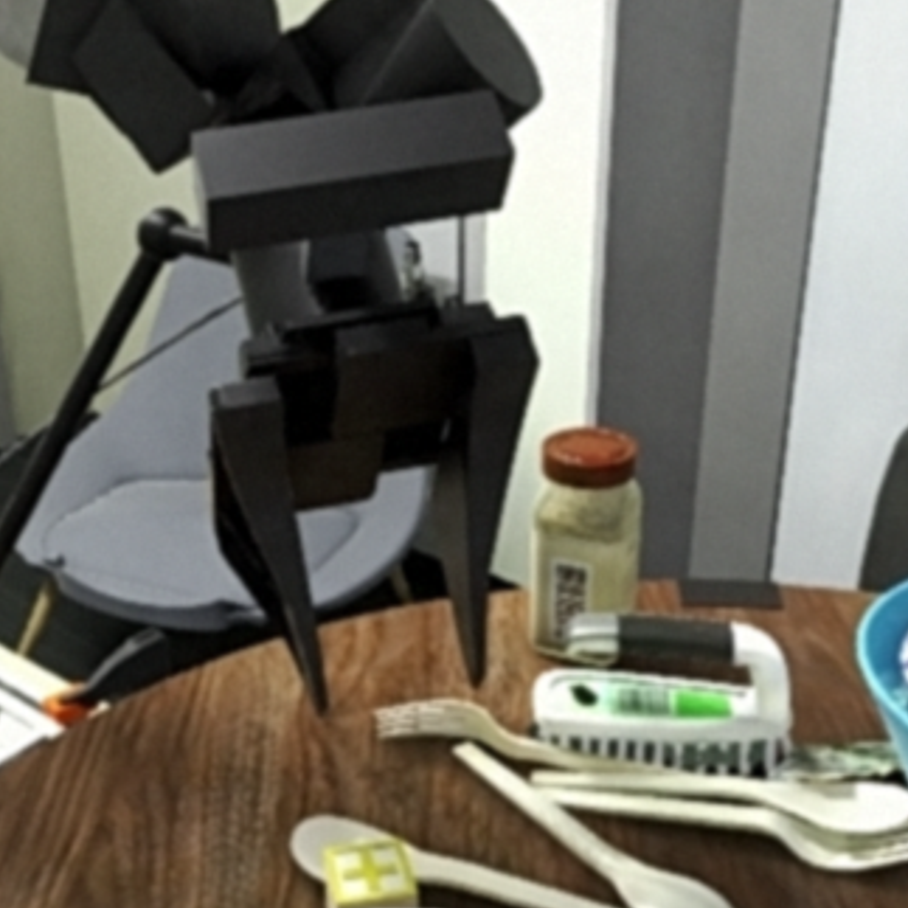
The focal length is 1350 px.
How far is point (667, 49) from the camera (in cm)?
205.6
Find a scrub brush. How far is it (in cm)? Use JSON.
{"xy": [757, 712], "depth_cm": 55.4}
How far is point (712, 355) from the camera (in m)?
2.165
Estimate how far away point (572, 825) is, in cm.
54.3
